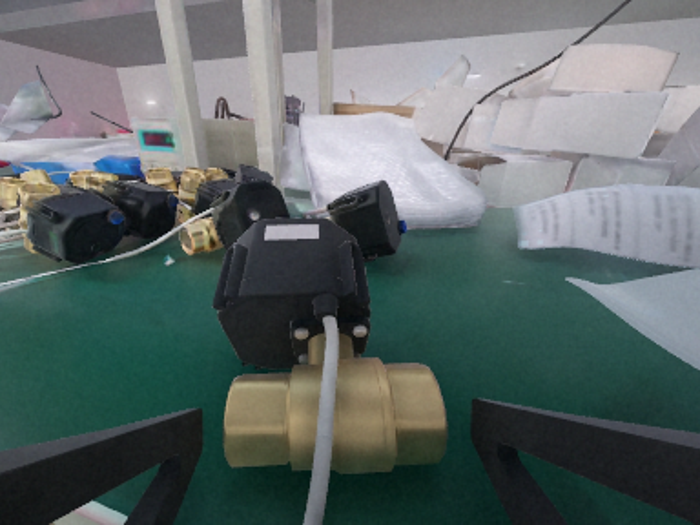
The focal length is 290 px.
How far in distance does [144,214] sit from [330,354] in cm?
30.6

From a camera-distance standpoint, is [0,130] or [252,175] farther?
[0,130]

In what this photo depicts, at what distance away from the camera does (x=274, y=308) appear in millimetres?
101

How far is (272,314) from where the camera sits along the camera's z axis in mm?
104

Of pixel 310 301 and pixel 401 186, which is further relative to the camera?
pixel 401 186

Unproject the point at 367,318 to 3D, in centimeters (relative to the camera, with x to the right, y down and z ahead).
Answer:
(0.5, 2.1, 11.1)

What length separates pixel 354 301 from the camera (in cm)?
10.4

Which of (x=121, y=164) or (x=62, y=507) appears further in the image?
(x=121, y=164)

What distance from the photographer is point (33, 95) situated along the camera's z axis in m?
0.67

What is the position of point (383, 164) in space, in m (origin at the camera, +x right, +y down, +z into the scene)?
(0.042, -0.139, 0.422)

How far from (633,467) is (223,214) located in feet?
0.88

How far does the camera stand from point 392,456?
0.09m

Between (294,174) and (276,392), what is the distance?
42.6 cm

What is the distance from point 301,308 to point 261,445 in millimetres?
43

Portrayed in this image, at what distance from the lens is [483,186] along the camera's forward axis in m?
0.49

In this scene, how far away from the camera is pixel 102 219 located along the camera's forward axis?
0.25 m

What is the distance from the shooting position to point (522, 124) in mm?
499
